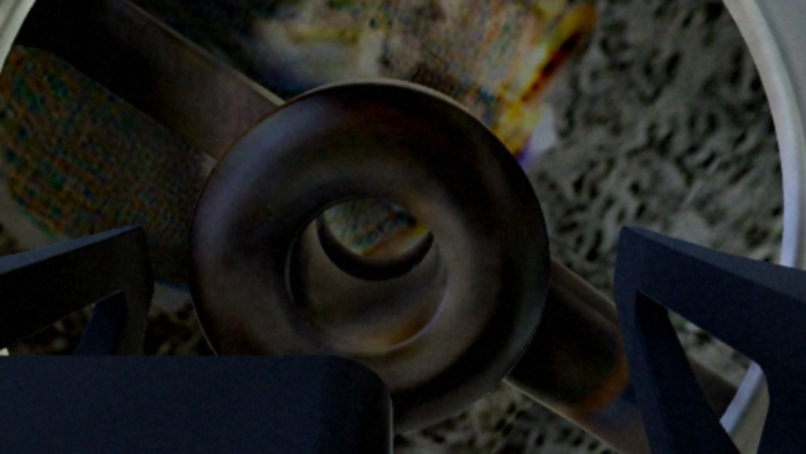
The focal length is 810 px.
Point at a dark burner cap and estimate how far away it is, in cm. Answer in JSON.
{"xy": [496, 296], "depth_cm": 14.9}
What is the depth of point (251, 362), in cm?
7.2
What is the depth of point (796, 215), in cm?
15.7
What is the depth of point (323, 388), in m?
0.069
